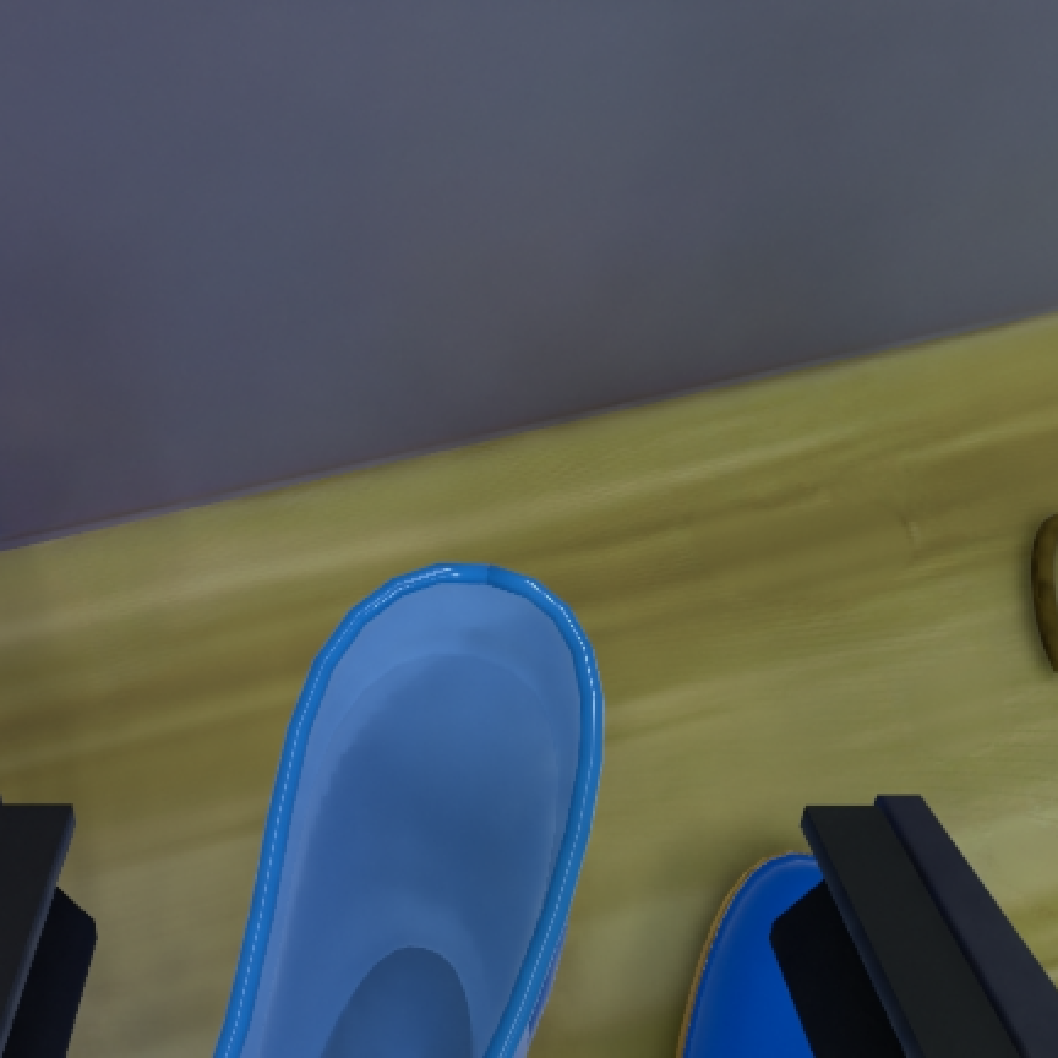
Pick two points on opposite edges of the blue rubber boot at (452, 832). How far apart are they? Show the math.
Real size ~ 3.0 cm
Opposite edges: (272, 792), (582, 861)
Size in pixels = sqrt((582 - 272)**2 + (861 - 792)**2) = 318 px
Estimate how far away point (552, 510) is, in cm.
42.5
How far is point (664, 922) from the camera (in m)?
0.354
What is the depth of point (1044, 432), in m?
0.440
